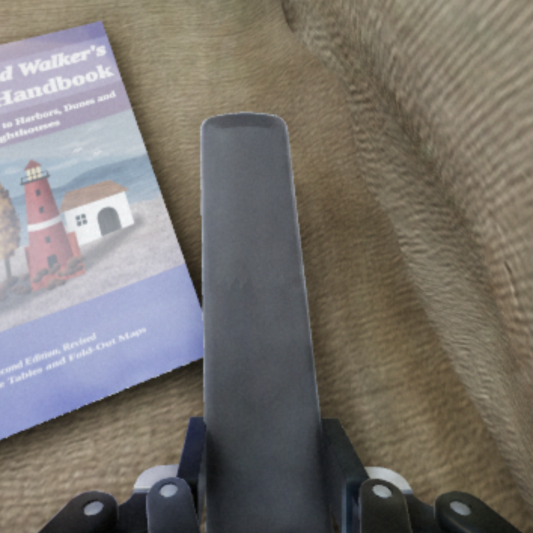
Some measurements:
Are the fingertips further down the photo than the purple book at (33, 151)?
Yes.
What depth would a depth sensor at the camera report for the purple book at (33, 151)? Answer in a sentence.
The camera depth at the purple book is 0.215 meters.
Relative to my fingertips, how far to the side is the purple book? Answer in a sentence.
Taken left-right from the claw, the purple book is located 0.126 meters left.
